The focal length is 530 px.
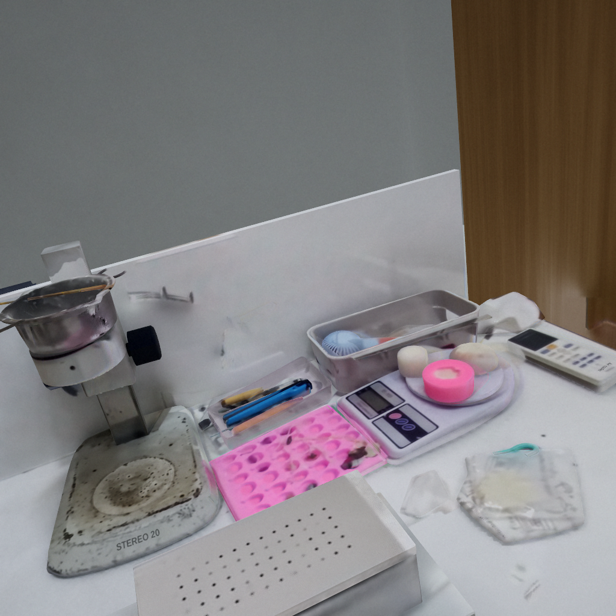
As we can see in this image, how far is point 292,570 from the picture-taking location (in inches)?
13.34

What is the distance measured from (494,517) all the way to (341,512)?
216 millimetres

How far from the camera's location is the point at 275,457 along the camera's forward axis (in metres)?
0.653

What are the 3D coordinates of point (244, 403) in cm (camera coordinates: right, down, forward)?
(-9.2, 14.0, 77.2)

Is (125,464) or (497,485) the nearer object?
(497,485)

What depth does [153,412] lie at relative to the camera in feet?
2.539

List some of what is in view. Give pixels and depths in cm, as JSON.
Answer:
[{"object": "white remote control", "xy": [540, 346], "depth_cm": 75.3}, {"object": "small clear plastic wrapper", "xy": [418, 498], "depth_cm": 54.5}, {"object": "pink round mould", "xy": [448, 377], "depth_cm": 66.6}, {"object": "lilac kitchen scale", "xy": [428, 421], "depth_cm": 65.1}, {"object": "clear plastic packet", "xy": [545, 499], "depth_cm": 52.3}, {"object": "grey stained stand", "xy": [153, 482], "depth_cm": 63.1}]

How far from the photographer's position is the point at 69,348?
511mm

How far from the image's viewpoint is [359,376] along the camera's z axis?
75.0cm

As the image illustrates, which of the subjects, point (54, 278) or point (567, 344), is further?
point (567, 344)

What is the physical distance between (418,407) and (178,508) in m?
0.314

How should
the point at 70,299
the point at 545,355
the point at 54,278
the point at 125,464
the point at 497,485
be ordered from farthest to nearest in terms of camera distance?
1. the point at 545,355
2. the point at 125,464
3. the point at 54,278
4. the point at 70,299
5. the point at 497,485

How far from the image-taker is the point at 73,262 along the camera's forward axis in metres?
0.621

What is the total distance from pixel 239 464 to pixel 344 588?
0.343 meters

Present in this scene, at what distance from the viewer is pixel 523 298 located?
0.909 metres

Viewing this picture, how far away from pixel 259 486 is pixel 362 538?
0.280 metres

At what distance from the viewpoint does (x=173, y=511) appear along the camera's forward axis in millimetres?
584

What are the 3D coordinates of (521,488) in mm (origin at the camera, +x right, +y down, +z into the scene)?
(215, 182, 534)
